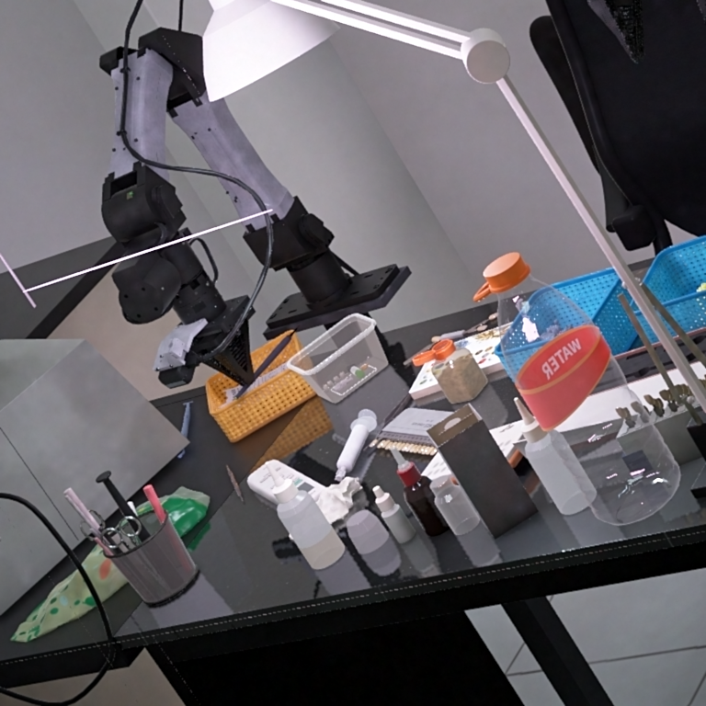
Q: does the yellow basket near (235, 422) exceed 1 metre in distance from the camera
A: yes
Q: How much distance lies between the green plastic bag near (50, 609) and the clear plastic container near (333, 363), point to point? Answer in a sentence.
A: The distance separating the green plastic bag near (50, 609) and the clear plastic container near (333, 363) is roughly 0.44 metres.
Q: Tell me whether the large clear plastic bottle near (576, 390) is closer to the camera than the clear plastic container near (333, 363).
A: yes
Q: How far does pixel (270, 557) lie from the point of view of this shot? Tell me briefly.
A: Pixel (270, 557) appears at a camera distance of 2.78 metres.
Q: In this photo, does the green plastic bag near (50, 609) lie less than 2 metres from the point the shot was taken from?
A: no
